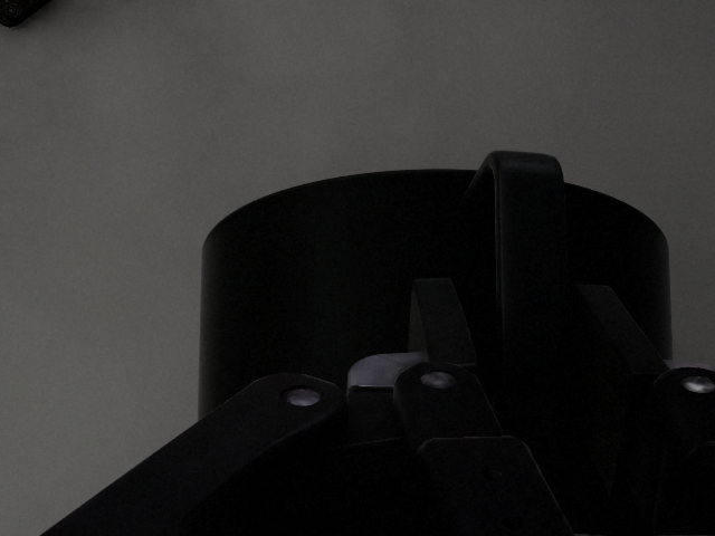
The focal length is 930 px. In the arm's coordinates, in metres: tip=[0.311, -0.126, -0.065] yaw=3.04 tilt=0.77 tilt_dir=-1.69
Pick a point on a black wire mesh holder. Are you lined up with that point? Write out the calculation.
Black wire mesh holder: pixel (28, 12)
Spot straight below the gripper: (487, 359)
Offset right in the picture ≈ -0.151 m
Offset up in the picture ≈ 0.177 m
Picture right, in the arm's axes = (cos(yaw), sin(yaw)) = (cos(3.04), sin(3.04)) = (-0.995, 0.101)
Picture up, in the arm's axes = (-sin(yaw), cos(yaw)) = (-0.101, -0.995)
Move = offset right · picture right + offset up · picture up = -0.151 · (-0.995, 0.101) + 0.177 · (-0.101, -0.995) = (0.132, -0.191) m
Goal = tip + move = (0.311, -0.126) + (0.132, -0.191) = (0.443, -0.317) m
Length of the move = √(0.132² + (-0.191)²) = 0.232 m
Lined up (within 0.02 m)? 0.232 ≥ 0.02, so no
